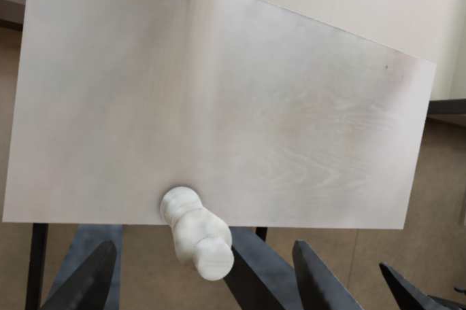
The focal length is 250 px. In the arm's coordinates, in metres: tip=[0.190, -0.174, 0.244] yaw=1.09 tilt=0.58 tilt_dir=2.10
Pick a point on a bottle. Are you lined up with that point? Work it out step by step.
Bottle: at (196, 225)
Going straight down, the gripper lands at: (149, 154)
Offset right in the image: about 0.036 m
Offset up in the image: about -0.058 m
Image right, in the arm's axes = (cos(yaw), sin(yaw)) = (cos(1.09), sin(1.09)) = (0.462, 0.887)
Image up, in the arm's axes = (-sin(yaw), cos(yaw)) = (-0.887, 0.462)
Move = offset right * image right + offset up * image up = 0.036 * (0.462, 0.887) + (-0.058) * (-0.887, 0.462) = (0.068, 0.005) m
New position = tip + move = (0.190, -0.174) + (0.068, 0.005) = (0.258, -0.169) m
Distance to move = sqrt(0.068^2 + 0.005^2) = 0.068 m
Lined up (within 0.02 m)? 0.068 >= 0.02, so no
